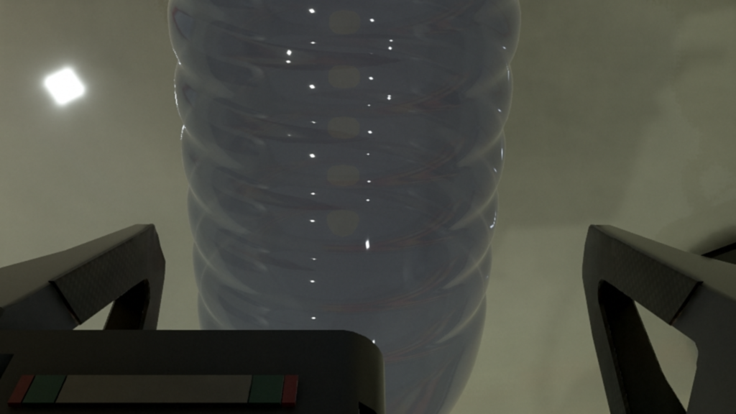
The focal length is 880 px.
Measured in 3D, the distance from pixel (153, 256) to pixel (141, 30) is eight centimetres.
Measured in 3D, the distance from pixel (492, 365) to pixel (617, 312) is thirteen centimetres.
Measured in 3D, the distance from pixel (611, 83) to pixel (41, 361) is nineteen centimetres.
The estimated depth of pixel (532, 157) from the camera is twenty-six centimetres.
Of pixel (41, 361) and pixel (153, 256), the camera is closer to pixel (41, 361).
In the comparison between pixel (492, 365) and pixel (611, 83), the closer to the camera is pixel (611, 83).
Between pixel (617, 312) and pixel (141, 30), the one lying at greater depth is pixel (141, 30).
